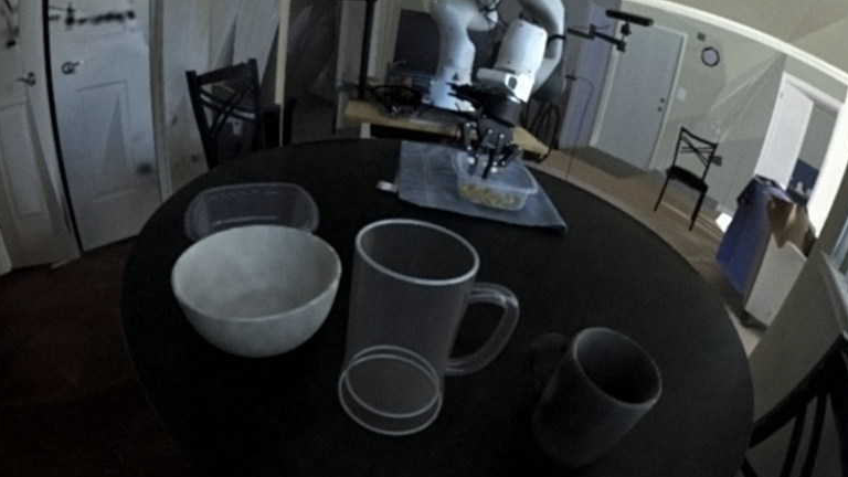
1. Pick the farther one: the blue grey towel located at (416, 186) or the clear glass mug located at (395, 303). Reply in plain English.
Comparing the blue grey towel located at (416, 186) with the clear glass mug located at (395, 303), the object at greater depth is the blue grey towel.
2. Does the clear glass mug located at (395, 303) measure less than 0.059 metres from side to side?
no
3. Edge to edge, how wide is the white bowl located at (258, 310)? Reply in plain English.
The breadth of the white bowl located at (258, 310) is about 0.144 metres.
